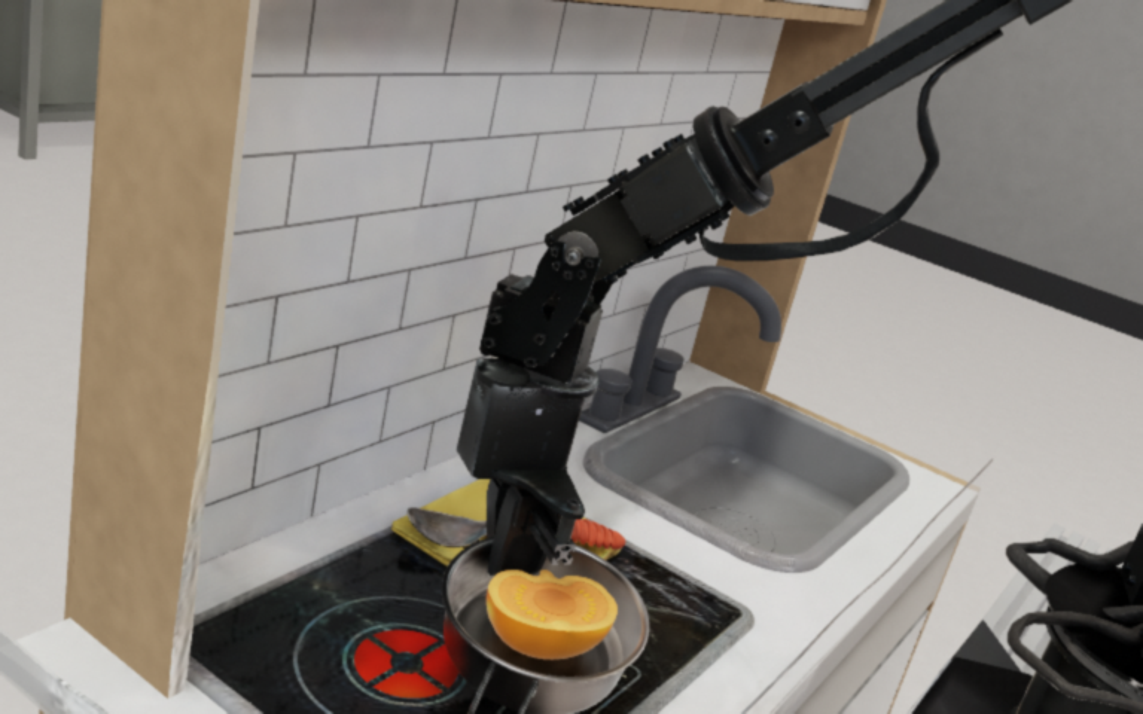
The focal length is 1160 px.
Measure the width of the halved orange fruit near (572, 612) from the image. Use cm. Roughly 6.0 centimeters.
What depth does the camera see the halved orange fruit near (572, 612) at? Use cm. I'd estimate 52.8 centimeters.
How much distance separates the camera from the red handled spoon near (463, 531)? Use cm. 66.6 centimeters from the camera.
